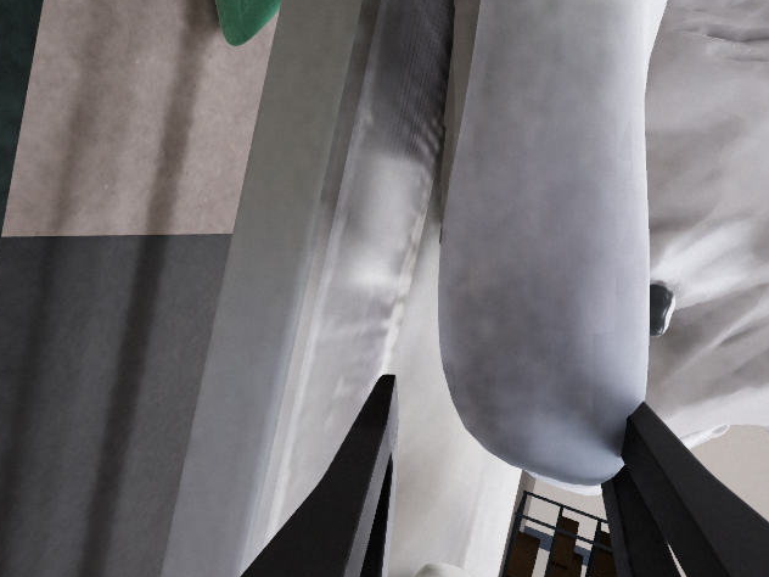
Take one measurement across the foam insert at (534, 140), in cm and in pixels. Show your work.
Physical size ≈ 3.8 cm
Opposite edges: (460, 128), (645, 159)
Apparent size = √((645 - 460)² + (159 - 128)²) = 188 px
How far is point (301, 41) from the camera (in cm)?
19.5
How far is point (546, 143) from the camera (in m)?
0.105
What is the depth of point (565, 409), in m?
0.094
